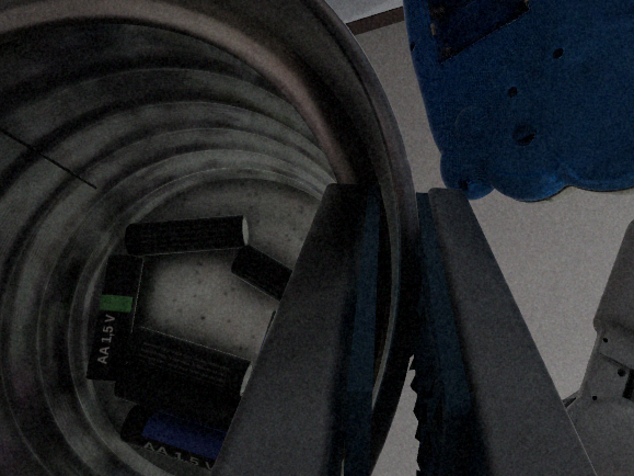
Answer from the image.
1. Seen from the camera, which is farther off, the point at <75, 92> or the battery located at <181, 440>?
the battery located at <181, 440>
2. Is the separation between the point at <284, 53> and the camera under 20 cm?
yes
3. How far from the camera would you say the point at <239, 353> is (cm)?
around 23.8 cm
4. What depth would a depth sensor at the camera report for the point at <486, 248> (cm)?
around 6.9 cm
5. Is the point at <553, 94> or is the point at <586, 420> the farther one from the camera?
the point at <586, 420>
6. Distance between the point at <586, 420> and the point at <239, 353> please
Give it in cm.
around 26.7 cm
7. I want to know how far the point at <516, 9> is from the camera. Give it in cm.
around 28.3 cm
